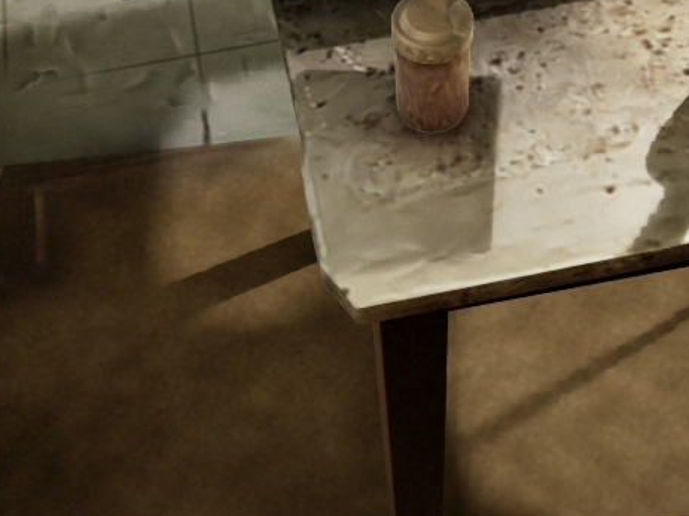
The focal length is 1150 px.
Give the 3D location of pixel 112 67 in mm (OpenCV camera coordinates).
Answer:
(-354, -290, 1759)

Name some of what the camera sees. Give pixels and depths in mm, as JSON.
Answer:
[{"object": "small cream topped jar", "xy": [441, 94], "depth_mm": 690}]

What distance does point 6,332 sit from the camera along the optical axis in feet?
4.972

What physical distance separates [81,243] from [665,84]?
102.8 cm

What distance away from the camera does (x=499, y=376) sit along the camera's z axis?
1434 millimetres

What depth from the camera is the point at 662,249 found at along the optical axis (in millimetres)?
667

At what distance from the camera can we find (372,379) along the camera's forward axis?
1.443 meters

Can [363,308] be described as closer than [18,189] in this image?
Yes

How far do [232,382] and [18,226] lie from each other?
403mm

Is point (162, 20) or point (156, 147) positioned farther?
point (162, 20)

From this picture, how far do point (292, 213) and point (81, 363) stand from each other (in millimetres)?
350

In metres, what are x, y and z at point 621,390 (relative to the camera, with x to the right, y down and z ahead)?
(0.340, 0.163, 1.414)

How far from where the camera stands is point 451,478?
4.484 feet

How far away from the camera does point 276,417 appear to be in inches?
56.07

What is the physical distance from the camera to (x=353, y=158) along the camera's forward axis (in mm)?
717

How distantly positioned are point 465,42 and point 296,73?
13.8cm

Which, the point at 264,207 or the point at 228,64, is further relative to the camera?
the point at 228,64

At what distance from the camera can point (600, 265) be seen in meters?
0.669
